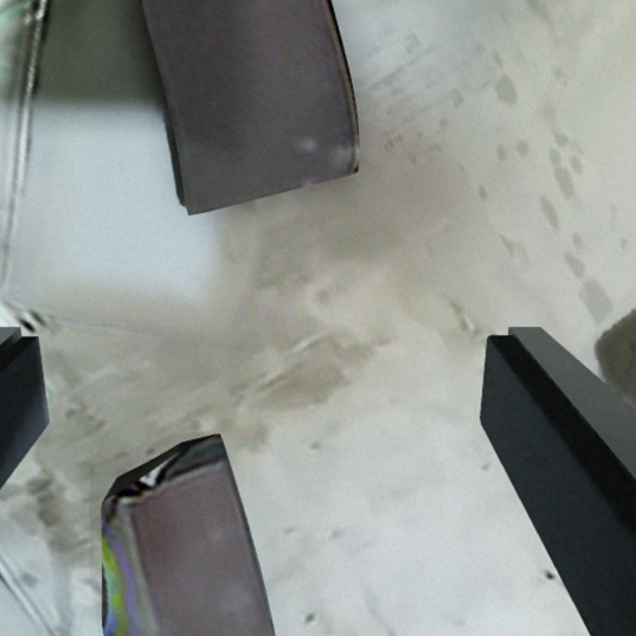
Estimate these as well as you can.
- Camera distance of point (114, 627)? Answer in a sentence.
- As far as I can tell, point (114, 627) is 21.3 centimetres from the camera.
- Work out how far the dark brown block located at (254, 65) is from the brown sanding block located at (153, 526). Answer in a sentence.
- Measured in 3D, the distance from the dark brown block located at (254, 65) to the brown sanding block located at (153, 526) is 13.4 centimetres.
- What distance is the dark brown block located at (254, 65) from the camera at? Answer in a sentence.
- Seen from the camera, the dark brown block located at (254, 65) lies at a depth of 18.3 centimetres.
